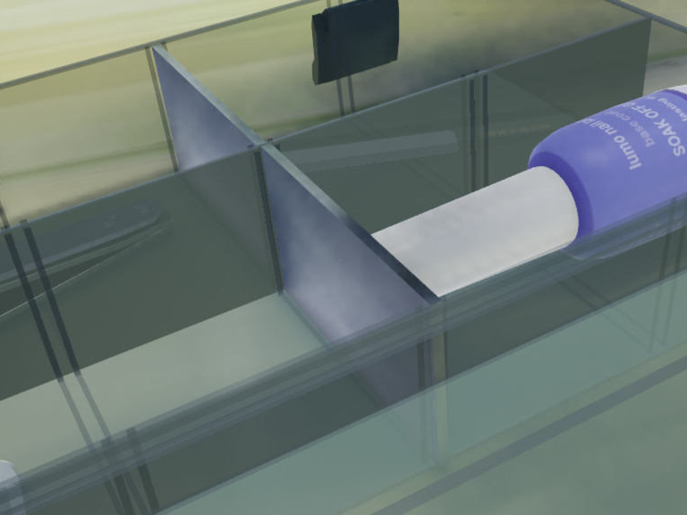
Question: Find the distance between the point at 356,269 and the camera. Give it in inches. Just the number.
Answer: 6.5

Question: Depth ordering question: the point at 666,173 in front of the point at 84,23 relative to the camera?
Answer: yes

Question: Hey, which is nearer the camera, the point at 146,24 or the point at 504,247?
Answer: point at 504,247

Question: In this picture, how far from the camera is the point at 301,195 (inches)? Just the number.
Answer: 6.9

Question: What is the distance between the camera and the point at 599,134 (inches)? Just the number.
Answer: 7.4

Question: what is distance between the point at 301,195 and the point at 84,23
Give it in inches. Just the number.
Answer: 8.4

